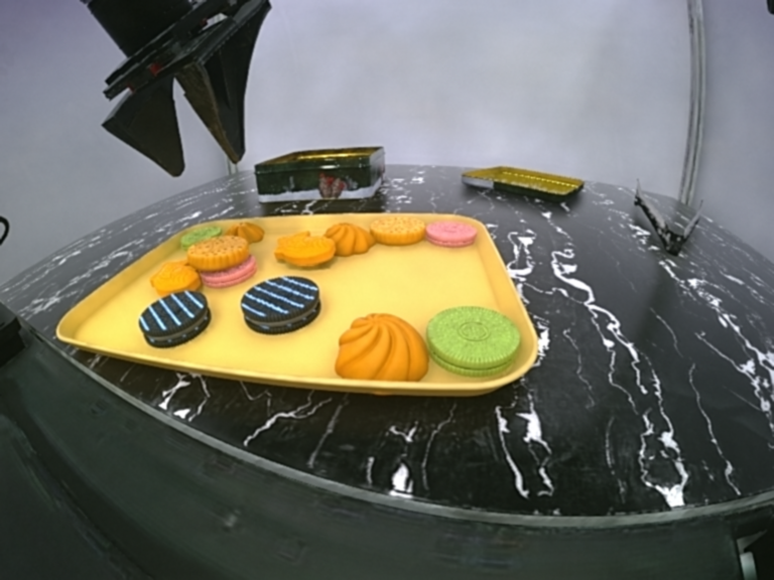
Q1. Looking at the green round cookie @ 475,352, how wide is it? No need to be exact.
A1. Approximately 4 cm.

